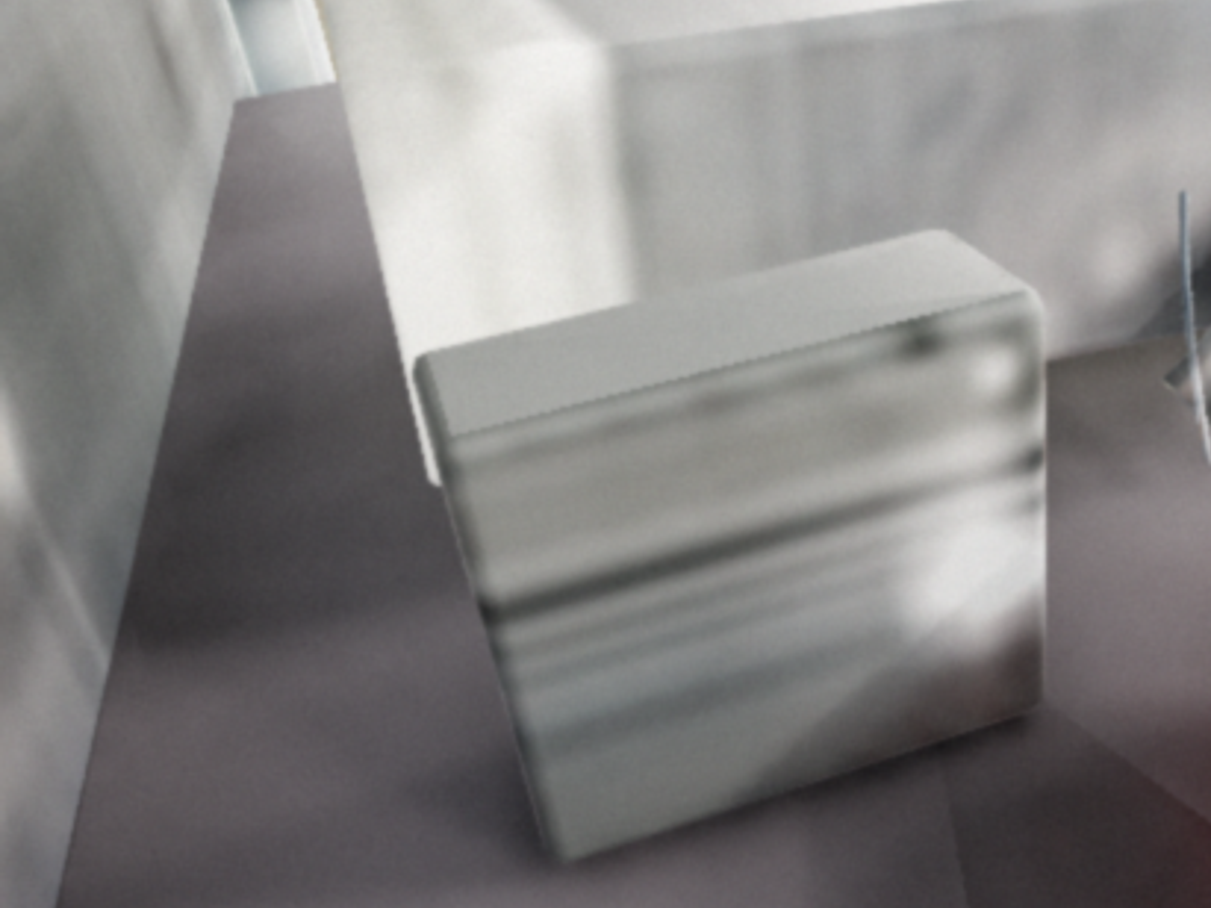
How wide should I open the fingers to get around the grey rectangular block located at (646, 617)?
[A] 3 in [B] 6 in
[A] 3 in
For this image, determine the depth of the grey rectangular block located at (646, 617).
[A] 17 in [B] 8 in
[B] 8 in
